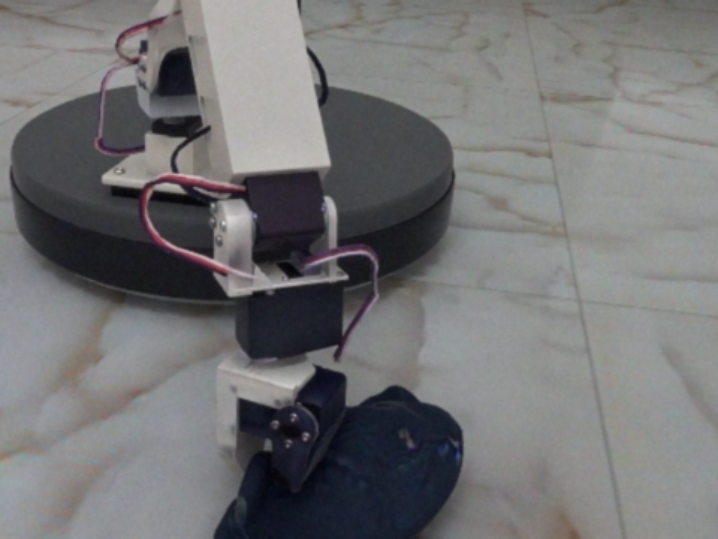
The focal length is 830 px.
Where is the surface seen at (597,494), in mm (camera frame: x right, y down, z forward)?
(122, 115, 428)

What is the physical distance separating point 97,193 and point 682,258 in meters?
0.464

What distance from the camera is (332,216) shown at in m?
0.360

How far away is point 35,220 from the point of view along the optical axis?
0.568m

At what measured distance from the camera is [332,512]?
1.236 feet

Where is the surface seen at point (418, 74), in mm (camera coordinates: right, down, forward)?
(85, -282, 1199)

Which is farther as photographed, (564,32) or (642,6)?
(642,6)

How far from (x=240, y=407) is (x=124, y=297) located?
0.239 meters

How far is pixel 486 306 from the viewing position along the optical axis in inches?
23.52

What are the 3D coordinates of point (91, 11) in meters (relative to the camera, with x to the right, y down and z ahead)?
(-0.487, -0.471, 1.496)

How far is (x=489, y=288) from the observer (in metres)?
0.622

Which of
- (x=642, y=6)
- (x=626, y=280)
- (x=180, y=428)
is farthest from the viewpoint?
(x=642, y=6)

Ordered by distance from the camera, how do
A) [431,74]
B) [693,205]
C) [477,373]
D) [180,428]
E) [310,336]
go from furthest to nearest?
[431,74]
[693,205]
[477,373]
[180,428]
[310,336]

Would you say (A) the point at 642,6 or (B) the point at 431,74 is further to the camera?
(A) the point at 642,6

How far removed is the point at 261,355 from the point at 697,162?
0.701 meters

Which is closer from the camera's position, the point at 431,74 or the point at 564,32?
the point at 431,74

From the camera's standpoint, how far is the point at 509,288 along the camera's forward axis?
62.4cm

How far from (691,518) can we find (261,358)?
0.231 m

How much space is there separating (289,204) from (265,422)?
0.099 meters

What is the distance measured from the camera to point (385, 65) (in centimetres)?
123.8

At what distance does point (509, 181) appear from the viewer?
826 millimetres

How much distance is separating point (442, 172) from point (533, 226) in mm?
149

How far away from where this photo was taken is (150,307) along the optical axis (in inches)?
22.34
